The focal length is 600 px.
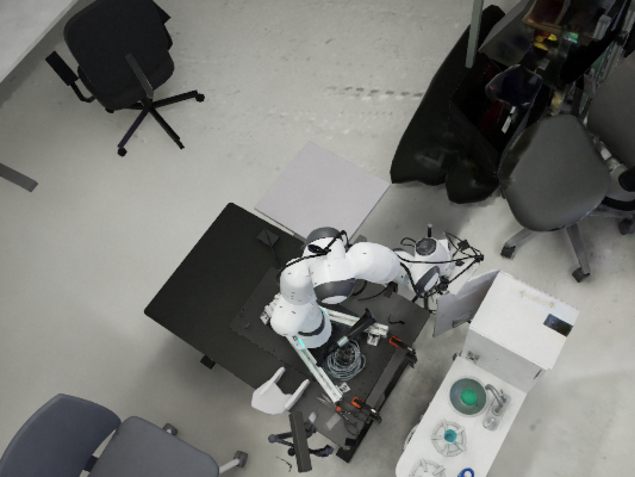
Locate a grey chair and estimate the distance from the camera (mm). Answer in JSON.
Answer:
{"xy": [577, 174], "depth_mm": 2699}

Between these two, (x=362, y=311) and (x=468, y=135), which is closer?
(x=362, y=311)

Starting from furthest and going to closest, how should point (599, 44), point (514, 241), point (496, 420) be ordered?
point (514, 241)
point (599, 44)
point (496, 420)

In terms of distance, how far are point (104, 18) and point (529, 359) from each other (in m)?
2.336

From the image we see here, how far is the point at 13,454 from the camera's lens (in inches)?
79.59

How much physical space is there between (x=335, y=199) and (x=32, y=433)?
57.29 inches

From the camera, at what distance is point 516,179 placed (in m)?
2.728

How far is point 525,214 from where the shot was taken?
2650 millimetres

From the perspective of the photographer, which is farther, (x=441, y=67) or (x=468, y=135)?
(x=441, y=67)

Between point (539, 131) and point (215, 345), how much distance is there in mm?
1784

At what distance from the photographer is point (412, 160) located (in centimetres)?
321.8

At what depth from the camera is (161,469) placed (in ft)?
7.802

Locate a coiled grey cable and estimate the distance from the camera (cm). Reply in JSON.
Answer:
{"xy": [355, 371], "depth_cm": 220.2}

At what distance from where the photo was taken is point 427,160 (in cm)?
321.0

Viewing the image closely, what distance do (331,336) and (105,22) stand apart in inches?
70.55

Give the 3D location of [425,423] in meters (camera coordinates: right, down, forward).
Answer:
(0.426, 0.729, 2.353)

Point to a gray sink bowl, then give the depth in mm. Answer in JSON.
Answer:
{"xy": [471, 384], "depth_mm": 2430}

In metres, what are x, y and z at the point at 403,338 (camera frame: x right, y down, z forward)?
(0.324, 0.375, 2.259)

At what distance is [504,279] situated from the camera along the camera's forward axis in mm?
2173

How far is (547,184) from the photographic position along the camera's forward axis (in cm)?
269.7
